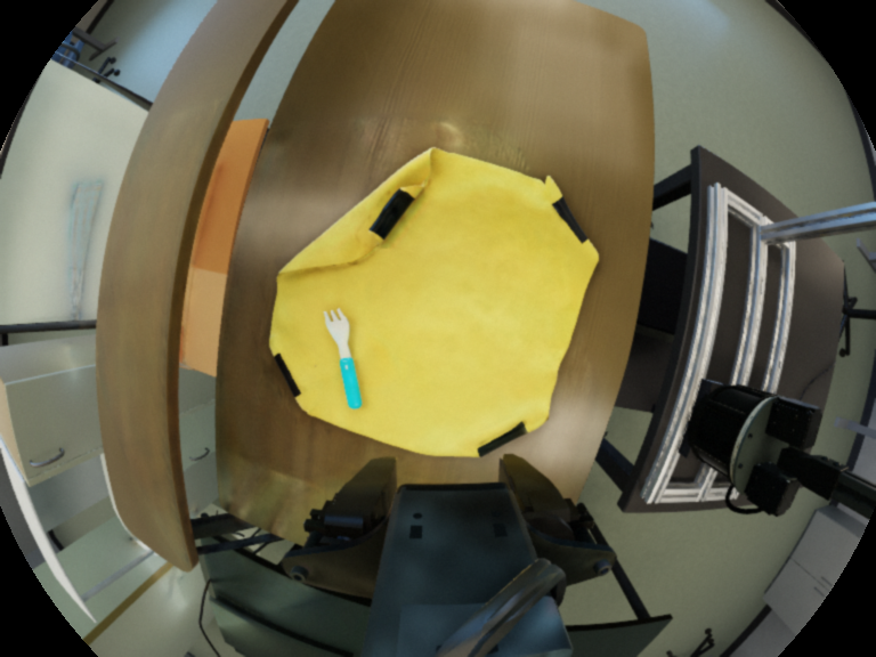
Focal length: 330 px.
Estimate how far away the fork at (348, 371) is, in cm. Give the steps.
Actual size: about 9.3 cm
Endpoints: (334, 312), (358, 408)
Apparent size = sqrt((358 - 334)^2 + (408 - 312)^2) = 99 px
Distance = focal length * actual size / apparent size = 330 * 9.3 / 99 = 31.0 cm
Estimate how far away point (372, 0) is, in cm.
27.4
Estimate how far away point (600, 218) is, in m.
0.29
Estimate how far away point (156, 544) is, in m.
0.21
